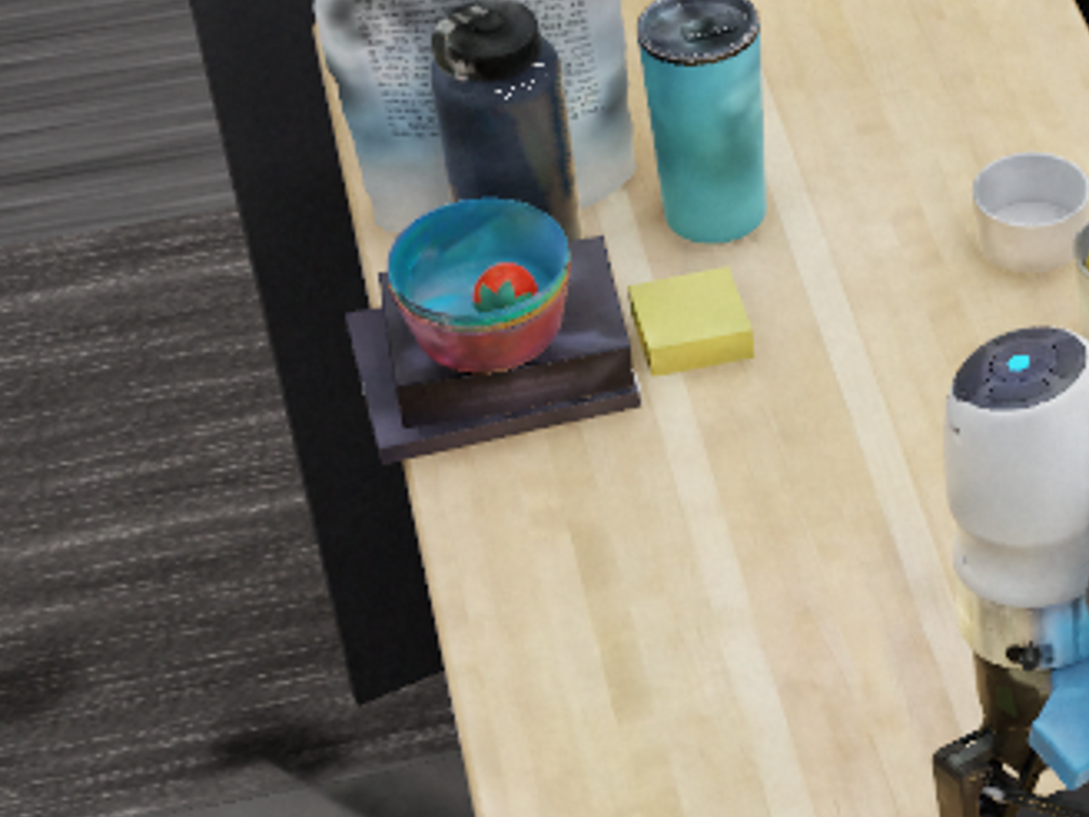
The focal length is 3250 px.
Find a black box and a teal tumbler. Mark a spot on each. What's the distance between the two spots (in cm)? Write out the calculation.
Black box: at (586, 330), depth ≈ 225.9 cm
Teal tumbler: at (698, 58), depth ≈ 227.7 cm
Offset in the image plane ≈ 20.7 cm
Depth offset = 227.7 - 225.9 = 1.8 cm
Distance = sqrt(offset in the image plane^2 + depth offset^2) = sqrt(20.7^2 + 1.8^2) = 20.8 cm
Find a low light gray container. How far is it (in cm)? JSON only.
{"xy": [1010, 207], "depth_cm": 242.3}
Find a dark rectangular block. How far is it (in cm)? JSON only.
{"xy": [370, 343], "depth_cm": 231.2}
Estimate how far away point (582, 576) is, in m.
2.168
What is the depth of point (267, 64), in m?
2.863
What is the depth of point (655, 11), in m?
2.326
